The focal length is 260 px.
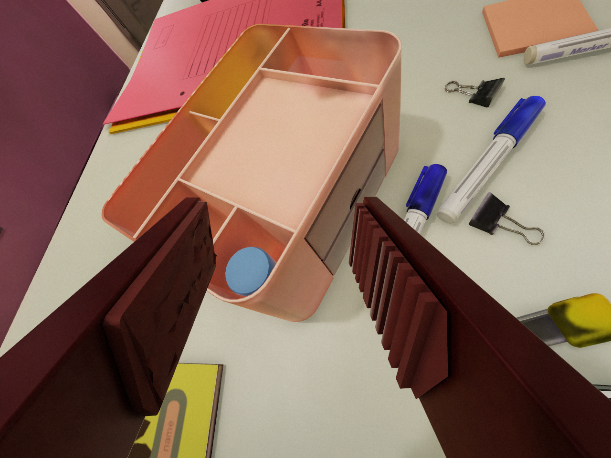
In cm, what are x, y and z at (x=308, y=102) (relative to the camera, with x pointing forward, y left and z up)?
(17.6, -0.2, 8.5)

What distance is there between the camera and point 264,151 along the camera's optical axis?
16.8 cm

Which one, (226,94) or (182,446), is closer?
(182,446)

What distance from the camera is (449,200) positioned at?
0.197 meters

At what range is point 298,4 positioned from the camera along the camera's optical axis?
366 millimetres

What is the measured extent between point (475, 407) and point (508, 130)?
0.785 ft

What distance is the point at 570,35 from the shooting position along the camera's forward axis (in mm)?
236

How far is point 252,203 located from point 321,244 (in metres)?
0.048

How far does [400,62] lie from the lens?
0.555 feet

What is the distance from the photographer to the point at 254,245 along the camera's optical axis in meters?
0.176

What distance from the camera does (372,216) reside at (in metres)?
0.065

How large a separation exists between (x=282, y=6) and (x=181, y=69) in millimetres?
171

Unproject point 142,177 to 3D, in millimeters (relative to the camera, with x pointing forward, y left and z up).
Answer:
(190, 118, 38)

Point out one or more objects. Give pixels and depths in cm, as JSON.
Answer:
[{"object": "black binder clip", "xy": [481, 222], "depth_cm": 19.1}, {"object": "blue capped white marker", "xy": [458, 199], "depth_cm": 19.4}]

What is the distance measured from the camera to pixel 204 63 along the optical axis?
0.370m

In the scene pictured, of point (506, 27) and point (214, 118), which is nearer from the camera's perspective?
point (214, 118)

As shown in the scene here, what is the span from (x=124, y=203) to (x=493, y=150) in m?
0.277

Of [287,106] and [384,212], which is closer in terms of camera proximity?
[384,212]
